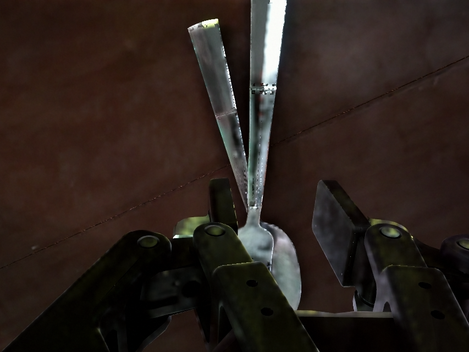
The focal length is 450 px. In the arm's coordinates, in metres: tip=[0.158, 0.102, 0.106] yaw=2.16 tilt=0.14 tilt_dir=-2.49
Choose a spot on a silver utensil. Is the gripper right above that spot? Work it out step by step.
Silver utensil: pixel (222, 89)
Going straight down, the gripper lands at: (249, 165)
Offset right in the picture ≈ -0.014 m
Offset up in the picture ≈ 0.037 m
Picture right, in the arm's axes = (cos(yaw), sin(yaw)) = (cos(2.16), sin(2.16)) = (-0.556, 0.831)
Picture up, in the arm's axes = (-sin(yaw), cos(yaw)) = (-0.831, -0.556)
Move = offset right × picture right + offset up × picture up = -0.014 × (-0.556, 0.831) + 0.037 × (-0.831, -0.556) = (-0.023, -0.032) m
Target = tip + move = (0.158, 0.102) + (-0.023, -0.032) = (0.135, 0.070) m
Length of the move = √((-0.023)² + (-0.032)²) = 0.039 m
Lined up (within 0.02 m)? 0.039 ≥ 0.02, so no
